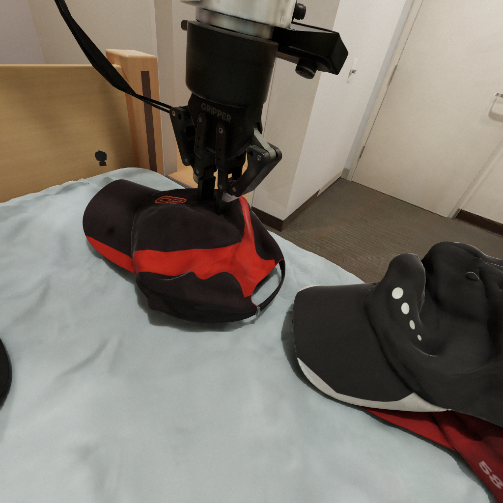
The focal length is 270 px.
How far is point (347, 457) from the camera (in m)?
0.23
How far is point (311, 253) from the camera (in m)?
0.44
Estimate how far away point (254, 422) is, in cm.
24.2
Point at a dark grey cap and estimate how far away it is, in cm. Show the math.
Location: (403, 329)
Opposite edges: (397, 255), (397, 410)
Size in pixels = 410 - 255 = 155 px
Real size ≈ 14.1 cm
Distance from the camera = focal length * real size / size in pixels = 270 * 14.1 / 155 = 24.6 cm
